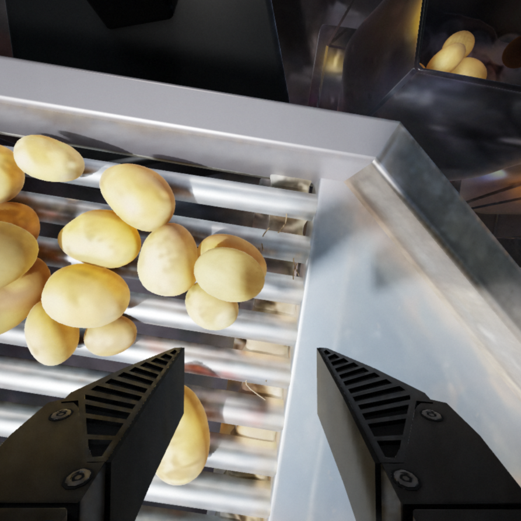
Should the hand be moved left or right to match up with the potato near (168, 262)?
left
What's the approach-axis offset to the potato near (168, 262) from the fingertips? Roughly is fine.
0.05 m
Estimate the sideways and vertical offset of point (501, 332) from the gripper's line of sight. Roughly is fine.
0.15 m to the right, 0.00 m up
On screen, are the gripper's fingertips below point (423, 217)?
yes
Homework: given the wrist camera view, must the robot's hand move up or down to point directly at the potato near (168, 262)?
up
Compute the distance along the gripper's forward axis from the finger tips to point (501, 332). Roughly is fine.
0.05 m
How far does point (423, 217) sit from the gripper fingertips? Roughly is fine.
0.12 m
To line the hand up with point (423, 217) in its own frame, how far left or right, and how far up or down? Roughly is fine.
0.10 m to the right, 0.07 m up
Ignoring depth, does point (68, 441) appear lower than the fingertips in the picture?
yes
